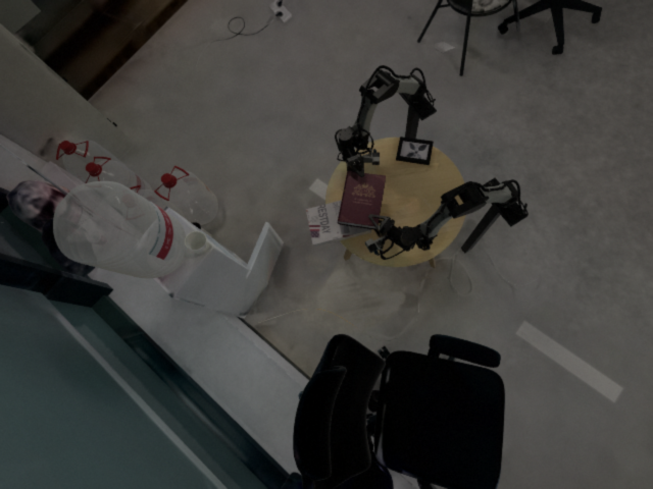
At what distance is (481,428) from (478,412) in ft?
0.207

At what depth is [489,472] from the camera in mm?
1545

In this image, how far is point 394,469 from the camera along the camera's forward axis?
161.1cm

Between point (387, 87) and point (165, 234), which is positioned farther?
point (387, 87)

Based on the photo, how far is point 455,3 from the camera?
7.850 ft

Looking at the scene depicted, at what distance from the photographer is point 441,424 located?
63.77 inches

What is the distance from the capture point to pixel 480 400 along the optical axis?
1.632 m

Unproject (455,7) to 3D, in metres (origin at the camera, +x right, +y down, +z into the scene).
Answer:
(0.790, -1.452, 2.366)

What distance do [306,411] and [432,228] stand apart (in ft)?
2.531

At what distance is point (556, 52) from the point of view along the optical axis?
2566 mm

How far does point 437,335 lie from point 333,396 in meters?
0.561

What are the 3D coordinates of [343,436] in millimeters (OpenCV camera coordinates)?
(60, 683, 1373)

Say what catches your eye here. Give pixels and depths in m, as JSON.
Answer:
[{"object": "office chair", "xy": [456, 423], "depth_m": 1.617}, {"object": "dark red hardcover book", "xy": [358, 198], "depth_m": 1.565}, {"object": "clear plastic water bottle", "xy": [171, 192], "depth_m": 2.185}]

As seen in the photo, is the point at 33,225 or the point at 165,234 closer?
the point at 165,234

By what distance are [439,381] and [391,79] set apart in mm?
1260

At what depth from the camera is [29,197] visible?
2035 mm

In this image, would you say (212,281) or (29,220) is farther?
(29,220)

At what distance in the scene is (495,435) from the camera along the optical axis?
159.4 cm
